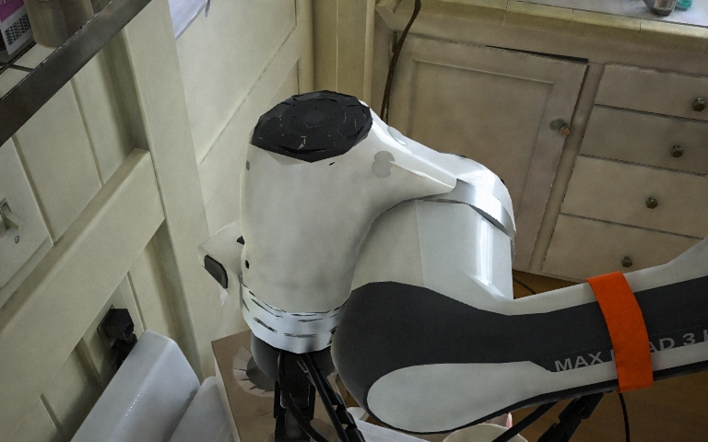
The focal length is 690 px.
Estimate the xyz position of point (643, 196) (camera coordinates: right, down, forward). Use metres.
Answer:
(0.791, -0.067, 1.892)

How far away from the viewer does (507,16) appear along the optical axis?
5.310 feet

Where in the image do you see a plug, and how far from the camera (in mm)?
[117, 327], 720 mm

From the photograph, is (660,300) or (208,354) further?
(208,354)

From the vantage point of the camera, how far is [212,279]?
980mm

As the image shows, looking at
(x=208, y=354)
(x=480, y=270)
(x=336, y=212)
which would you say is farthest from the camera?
(x=208, y=354)

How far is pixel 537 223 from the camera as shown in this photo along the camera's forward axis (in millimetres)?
2056

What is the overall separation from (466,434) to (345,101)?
37.4cm

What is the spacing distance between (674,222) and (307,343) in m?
1.714

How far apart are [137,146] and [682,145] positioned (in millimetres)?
1478

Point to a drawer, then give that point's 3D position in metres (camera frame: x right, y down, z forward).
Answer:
(601, 130), at (0.638, -0.234, 1.782)

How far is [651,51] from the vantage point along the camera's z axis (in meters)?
1.614

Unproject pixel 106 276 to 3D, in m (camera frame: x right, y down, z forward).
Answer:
(-0.250, 0.056, 0.698)

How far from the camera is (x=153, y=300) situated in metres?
0.859

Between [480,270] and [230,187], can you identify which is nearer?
[480,270]

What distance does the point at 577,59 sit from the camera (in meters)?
1.675

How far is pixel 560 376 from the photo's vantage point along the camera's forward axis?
1.141 ft

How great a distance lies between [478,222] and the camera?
403 mm

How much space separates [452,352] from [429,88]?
156.7cm
